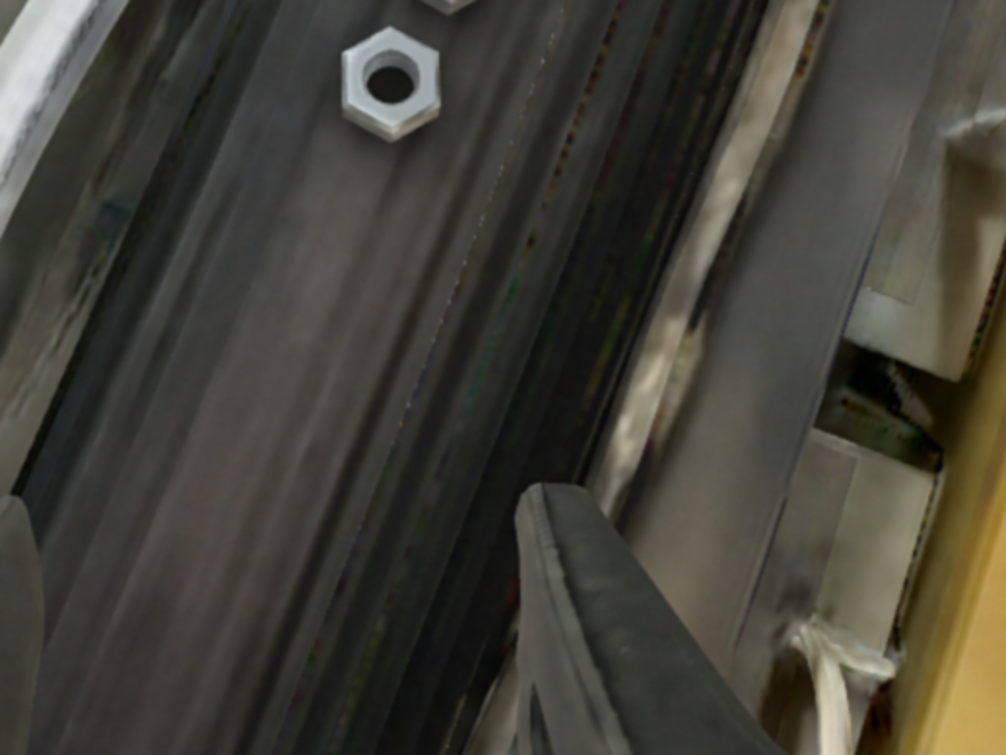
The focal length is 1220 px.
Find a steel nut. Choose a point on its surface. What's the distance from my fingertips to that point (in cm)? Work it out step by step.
Where the fingertips would meet: pixel (276, 542), depth ≈ 9.9 cm
Steel nut: pixel (387, 121), depth ≈ 21.7 cm
Forward = object depth − fingertip depth = 21.7 − 9.9 = 11.8 cm
Right of the fingertips ≈ 0.9 cm
Down from the fingertips ≈ -4.7 cm
Straight-line distance = √(forward² + right² + down²) = √(11.8² + 0.9² + (-4.7)²) = 12.7 cm
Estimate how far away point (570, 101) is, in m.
0.23
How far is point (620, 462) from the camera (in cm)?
25.5
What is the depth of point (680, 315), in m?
0.26
